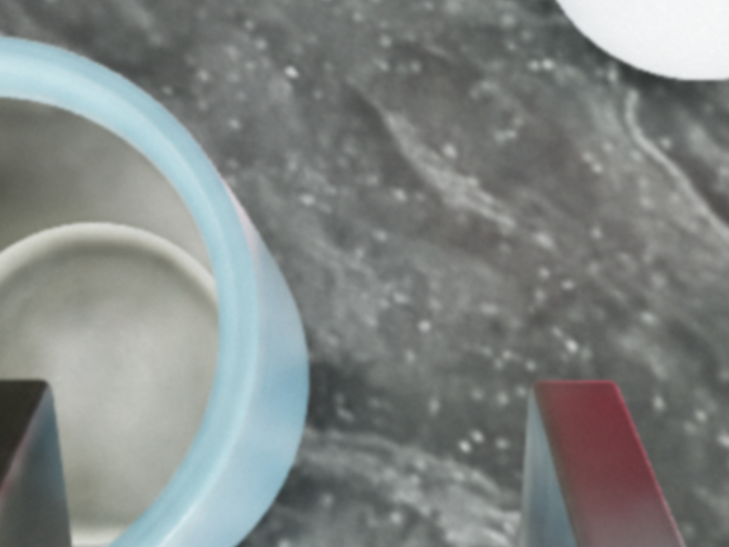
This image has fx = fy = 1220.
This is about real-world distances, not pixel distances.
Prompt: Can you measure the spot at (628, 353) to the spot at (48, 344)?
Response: 11.5 centimeters

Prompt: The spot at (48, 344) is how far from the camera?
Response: 24.0 centimeters

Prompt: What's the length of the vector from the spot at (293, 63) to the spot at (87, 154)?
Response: 7.1 centimeters

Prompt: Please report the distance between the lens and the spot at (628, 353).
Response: 24.2 centimeters

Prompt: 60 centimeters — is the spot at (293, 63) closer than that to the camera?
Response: yes

